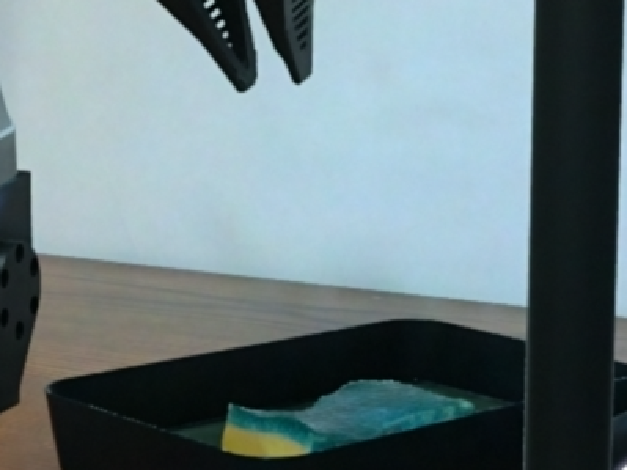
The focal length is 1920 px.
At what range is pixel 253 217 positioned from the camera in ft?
4.908

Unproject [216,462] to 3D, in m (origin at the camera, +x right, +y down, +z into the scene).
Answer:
(-0.043, 0.100, 0.853)

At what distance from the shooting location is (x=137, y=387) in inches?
39.53

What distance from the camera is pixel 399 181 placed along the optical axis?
4.692ft

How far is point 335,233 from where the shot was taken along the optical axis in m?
1.463

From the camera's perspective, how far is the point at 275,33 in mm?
905

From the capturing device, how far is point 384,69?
1424mm

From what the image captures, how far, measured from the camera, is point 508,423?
927 mm

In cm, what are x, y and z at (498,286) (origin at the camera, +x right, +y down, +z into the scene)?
(13.6, 3.8, 140.3)

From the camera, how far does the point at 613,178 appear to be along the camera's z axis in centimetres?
51.9

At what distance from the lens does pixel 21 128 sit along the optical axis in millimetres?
1592

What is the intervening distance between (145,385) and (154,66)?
0.557 meters

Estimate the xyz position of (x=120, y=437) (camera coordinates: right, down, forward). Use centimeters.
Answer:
(-9.0, 9.4, 90.9)
